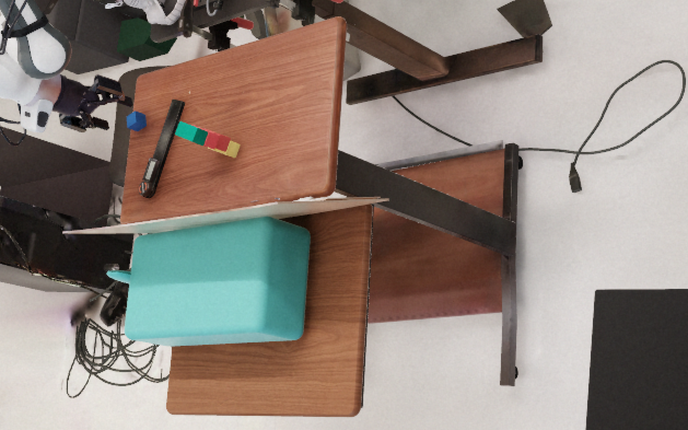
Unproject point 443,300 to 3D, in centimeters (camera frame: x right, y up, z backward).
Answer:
(23.7, -20.3, -256.3)

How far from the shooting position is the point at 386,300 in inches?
105.51

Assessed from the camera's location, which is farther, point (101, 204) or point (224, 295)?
point (101, 204)

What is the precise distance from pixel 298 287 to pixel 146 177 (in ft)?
1.43

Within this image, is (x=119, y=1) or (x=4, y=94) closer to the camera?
(x=4, y=94)

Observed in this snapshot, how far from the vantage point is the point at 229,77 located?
86.05 inches

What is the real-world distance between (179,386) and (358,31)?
2.961 ft

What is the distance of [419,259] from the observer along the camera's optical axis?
2.64m

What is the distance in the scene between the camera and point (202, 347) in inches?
88.87

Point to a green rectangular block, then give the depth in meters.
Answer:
[184,129], 2.052 meters

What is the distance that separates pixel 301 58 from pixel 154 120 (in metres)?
0.43

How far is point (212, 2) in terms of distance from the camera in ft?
7.51

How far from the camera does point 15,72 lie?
2.04 metres

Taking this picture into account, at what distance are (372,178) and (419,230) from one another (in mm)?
597

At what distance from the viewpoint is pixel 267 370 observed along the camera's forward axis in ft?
6.96

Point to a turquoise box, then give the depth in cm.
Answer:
(243, 258), 204.0 cm

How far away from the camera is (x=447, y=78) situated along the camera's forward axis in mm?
2721

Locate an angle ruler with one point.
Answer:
[149,188]

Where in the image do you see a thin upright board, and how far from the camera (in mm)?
(241, 215), 1985 mm

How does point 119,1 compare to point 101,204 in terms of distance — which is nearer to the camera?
point 119,1

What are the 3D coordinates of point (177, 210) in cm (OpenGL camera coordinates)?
(-34.0, 0.9, -219.5)
